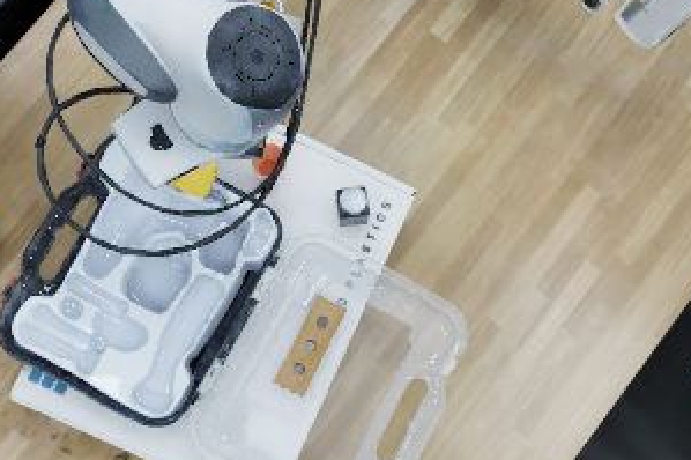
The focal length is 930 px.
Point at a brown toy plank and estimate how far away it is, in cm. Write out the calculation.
Location: (320, 340)
Opposite edges: (287, 390), (332, 302)
Apparent size = √((332 − 287)² + (390 − 302)²) = 99 px
Physical size ≈ 11.5 cm
Depth = focal length × physical size / apparent size = 930 × 11.5 / 99 = 108.0 cm
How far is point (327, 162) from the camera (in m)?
1.109
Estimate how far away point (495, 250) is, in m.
1.243
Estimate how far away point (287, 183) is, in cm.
110.2
